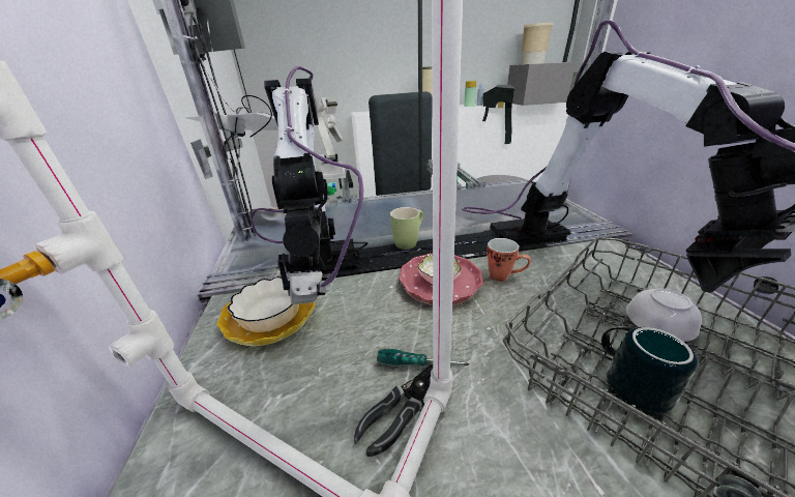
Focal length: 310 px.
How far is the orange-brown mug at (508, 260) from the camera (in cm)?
74.6
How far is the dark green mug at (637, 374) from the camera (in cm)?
45.7
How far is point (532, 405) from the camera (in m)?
0.48
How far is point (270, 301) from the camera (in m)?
0.69
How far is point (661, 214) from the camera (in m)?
0.84
